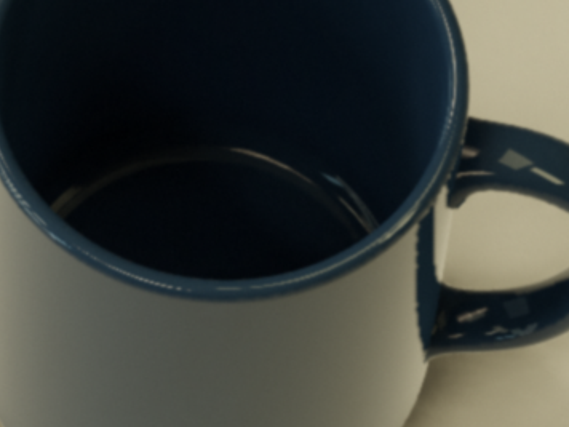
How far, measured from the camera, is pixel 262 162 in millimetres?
1155

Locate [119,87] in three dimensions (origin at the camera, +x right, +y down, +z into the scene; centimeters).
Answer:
(-2.8, -2.2, 113.6)

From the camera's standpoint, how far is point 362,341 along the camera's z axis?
3.533ft

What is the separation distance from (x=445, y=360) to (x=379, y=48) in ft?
0.229

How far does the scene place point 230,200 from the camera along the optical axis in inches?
45.36

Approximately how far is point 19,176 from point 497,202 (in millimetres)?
136

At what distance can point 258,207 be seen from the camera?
1.152m

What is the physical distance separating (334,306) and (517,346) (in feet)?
0.235

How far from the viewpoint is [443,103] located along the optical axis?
42.18 inches

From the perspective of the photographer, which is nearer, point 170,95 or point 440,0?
point 440,0

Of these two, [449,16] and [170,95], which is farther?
[170,95]

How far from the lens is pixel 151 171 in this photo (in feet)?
3.786

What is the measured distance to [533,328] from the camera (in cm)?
111.7

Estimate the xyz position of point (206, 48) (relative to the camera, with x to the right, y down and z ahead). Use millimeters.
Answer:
(-13, -28, 1131)

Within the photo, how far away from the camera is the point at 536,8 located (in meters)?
1.180

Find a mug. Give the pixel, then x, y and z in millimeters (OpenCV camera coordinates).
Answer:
(213, 114), at (-12, -17, 1152)
